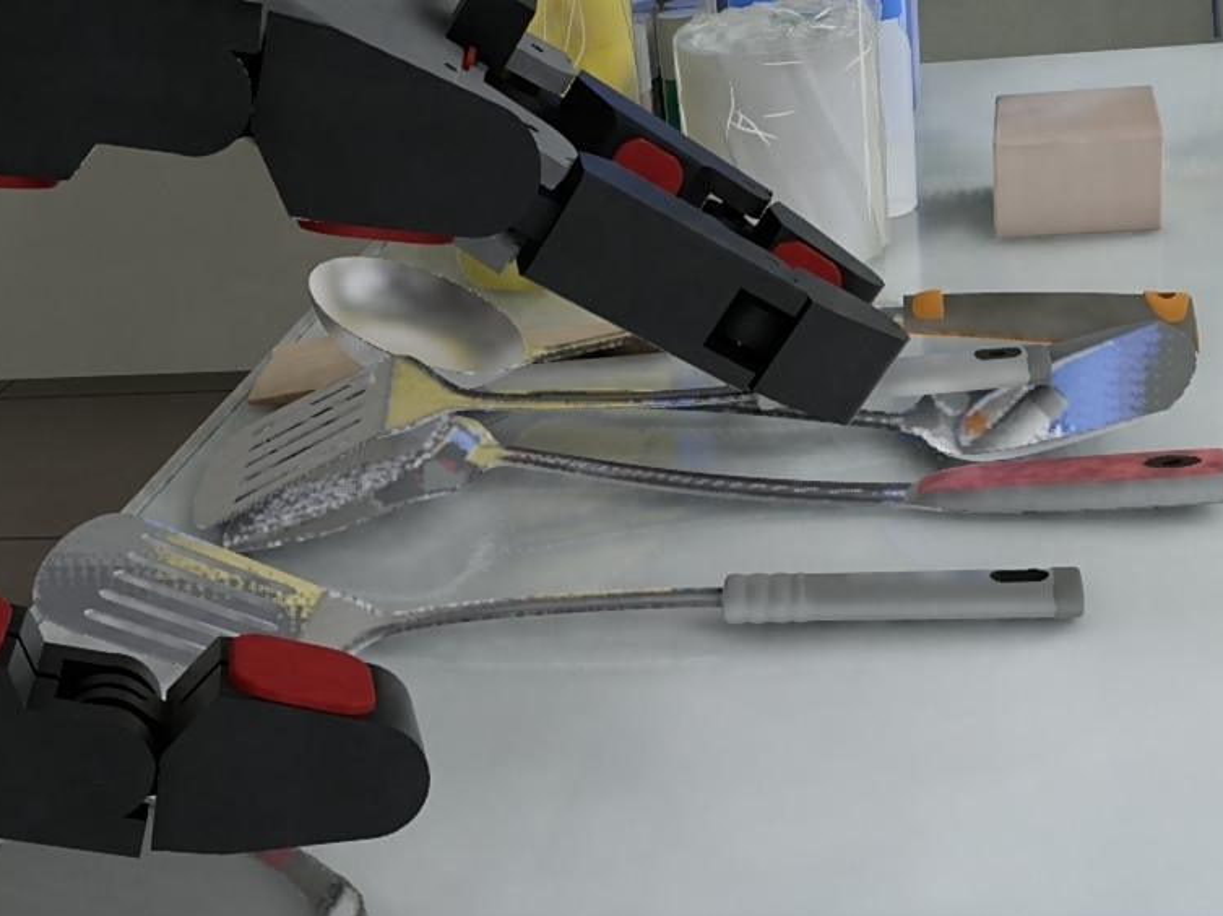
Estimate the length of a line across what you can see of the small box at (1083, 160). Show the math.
Physical span ≈ 7.7 cm
Endpoints: (992, 165), (1164, 157)
Span in the image = √((1164 - 992)² + (165 - 157)²) = 172 px
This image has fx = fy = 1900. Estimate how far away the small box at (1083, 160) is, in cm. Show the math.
Distance = focal length × physical span / span in the image = 1900 × 7.7 / 172 = 85.1 cm
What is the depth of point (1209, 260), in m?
0.844
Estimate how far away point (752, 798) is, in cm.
51.4
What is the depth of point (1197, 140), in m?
1.009
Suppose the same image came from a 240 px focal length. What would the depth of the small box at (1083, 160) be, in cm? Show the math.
Distance = focal length × physical span / span in the image = 240 × 7.7 / 172 = 10.7 cm
